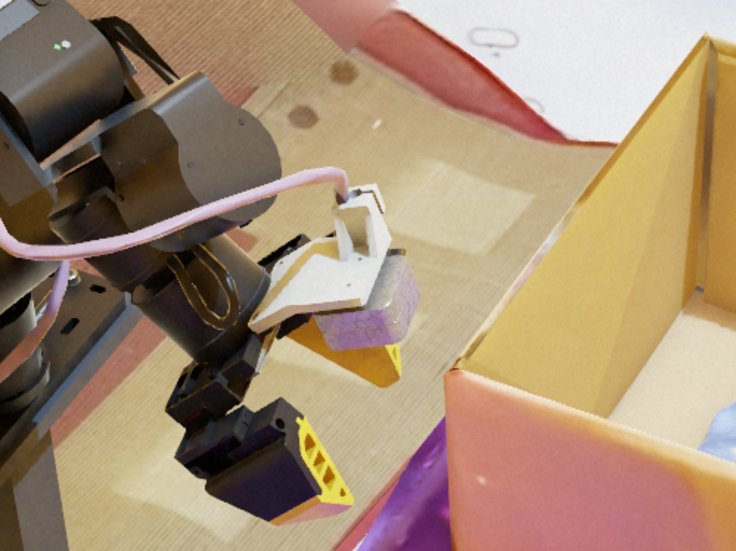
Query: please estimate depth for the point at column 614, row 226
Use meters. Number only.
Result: 1.222
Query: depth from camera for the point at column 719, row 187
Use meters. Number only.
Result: 1.325
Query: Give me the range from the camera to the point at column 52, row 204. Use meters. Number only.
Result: 1.240
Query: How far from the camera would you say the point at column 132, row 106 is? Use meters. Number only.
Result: 1.131
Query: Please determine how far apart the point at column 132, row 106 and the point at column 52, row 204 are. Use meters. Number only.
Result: 0.130
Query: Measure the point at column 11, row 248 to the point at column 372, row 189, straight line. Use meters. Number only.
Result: 0.195
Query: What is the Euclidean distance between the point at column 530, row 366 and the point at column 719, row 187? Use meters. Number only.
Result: 0.215
